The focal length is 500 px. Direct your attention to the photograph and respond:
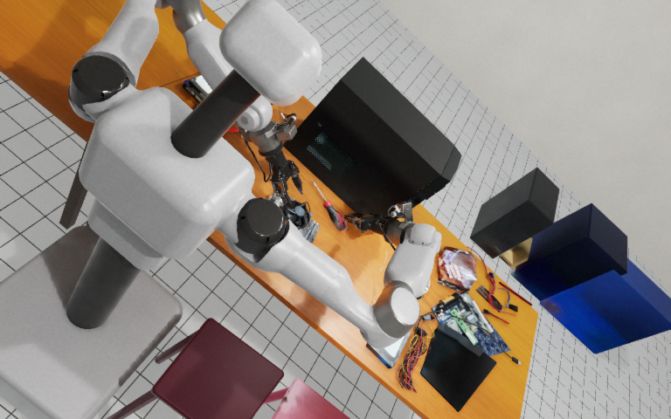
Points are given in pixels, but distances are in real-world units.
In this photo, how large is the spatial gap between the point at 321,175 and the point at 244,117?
466mm

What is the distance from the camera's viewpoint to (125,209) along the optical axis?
0.99 m

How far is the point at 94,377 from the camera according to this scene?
1.51m

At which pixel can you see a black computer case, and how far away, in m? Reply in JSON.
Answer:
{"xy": [383, 167], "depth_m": 1.551}

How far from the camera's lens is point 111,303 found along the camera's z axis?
1.42 m

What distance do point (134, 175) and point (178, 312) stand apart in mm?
953

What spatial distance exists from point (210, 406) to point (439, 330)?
0.74 metres

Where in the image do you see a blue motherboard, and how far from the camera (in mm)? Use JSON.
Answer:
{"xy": [459, 301], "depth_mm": 1770}

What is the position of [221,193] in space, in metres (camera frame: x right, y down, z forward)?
(-0.215, -0.030, 0.943)

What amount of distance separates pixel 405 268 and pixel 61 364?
1060 millimetres

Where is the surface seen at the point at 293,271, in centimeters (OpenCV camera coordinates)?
(-8.4, 12.6, 101.0)

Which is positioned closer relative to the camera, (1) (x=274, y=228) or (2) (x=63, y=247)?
(1) (x=274, y=228)

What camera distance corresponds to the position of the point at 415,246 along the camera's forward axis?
4.232 ft

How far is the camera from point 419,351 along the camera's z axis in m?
1.55

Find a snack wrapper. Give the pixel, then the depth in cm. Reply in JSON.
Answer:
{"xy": [453, 273], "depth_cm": 178.1}

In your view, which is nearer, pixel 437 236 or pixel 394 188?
pixel 437 236

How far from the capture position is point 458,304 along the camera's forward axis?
1.76m

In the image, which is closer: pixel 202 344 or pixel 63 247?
pixel 202 344

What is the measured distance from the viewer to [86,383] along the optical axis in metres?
1.49

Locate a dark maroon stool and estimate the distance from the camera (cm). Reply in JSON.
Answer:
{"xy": [214, 383], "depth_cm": 142.3}

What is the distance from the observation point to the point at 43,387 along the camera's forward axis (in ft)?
4.67

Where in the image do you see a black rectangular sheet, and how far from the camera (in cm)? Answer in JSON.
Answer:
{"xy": [451, 356], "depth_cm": 161.6}
